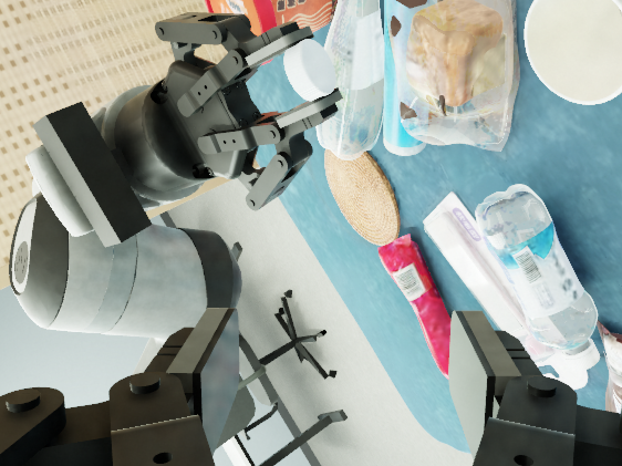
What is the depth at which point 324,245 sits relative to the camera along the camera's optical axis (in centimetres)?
102.4

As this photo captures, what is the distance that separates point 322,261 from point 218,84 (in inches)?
28.32

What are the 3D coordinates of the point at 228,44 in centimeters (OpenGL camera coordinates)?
(-4.7, 10.9, -35.8)

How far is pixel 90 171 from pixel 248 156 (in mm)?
99

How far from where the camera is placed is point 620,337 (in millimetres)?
525

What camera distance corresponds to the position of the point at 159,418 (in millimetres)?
102

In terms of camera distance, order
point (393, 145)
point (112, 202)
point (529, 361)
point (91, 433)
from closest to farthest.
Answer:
1. point (91, 433)
2. point (529, 361)
3. point (112, 202)
4. point (393, 145)

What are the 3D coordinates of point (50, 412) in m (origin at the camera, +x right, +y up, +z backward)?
(-0.042, -0.029, -0.105)

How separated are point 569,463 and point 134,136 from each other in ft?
1.245

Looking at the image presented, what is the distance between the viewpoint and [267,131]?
0.365 m

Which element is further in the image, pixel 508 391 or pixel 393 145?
pixel 393 145

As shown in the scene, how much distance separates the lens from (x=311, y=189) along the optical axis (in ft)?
3.152

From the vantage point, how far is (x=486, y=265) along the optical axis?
25.80 inches

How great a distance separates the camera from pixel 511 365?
0.120 metres

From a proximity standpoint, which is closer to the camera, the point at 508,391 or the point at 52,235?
the point at 508,391

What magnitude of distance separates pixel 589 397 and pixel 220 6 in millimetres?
543

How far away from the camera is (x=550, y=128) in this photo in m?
0.489
